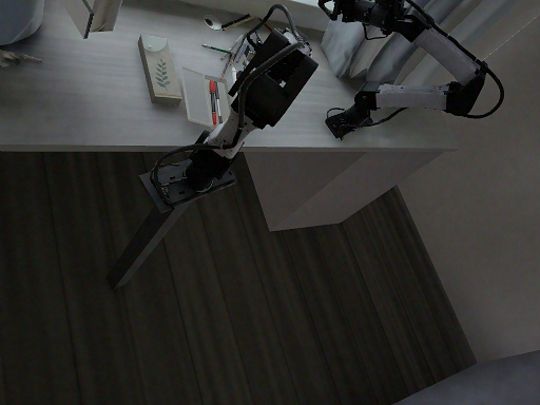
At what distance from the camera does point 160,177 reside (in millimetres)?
984

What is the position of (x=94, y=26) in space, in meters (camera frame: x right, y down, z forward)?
(-0.355, -0.355, 0.910)

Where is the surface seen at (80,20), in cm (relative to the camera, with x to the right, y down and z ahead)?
(-37.6, -36.2, 89.4)

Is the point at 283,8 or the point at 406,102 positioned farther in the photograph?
the point at 406,102

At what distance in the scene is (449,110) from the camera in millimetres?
1223

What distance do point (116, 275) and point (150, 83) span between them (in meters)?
0.703

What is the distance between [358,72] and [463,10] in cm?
40.8

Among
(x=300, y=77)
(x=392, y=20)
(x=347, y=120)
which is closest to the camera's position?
(x=300, y=77)

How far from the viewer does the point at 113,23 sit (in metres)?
0.933

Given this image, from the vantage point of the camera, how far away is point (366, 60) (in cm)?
159.4

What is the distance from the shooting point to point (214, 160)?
952mm

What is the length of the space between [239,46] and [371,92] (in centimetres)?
41.3

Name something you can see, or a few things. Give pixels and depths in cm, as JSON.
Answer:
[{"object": "pale grey pencil case", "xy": [194, 108], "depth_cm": 112.7}, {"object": "beige pencil case", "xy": [151, 46], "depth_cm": 112.5}]

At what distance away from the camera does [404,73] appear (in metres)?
1.533

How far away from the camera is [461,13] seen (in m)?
1.285

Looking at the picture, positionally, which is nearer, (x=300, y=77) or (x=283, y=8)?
(x=300, y=77)

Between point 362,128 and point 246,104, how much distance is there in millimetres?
836

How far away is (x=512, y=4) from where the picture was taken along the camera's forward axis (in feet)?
4.367
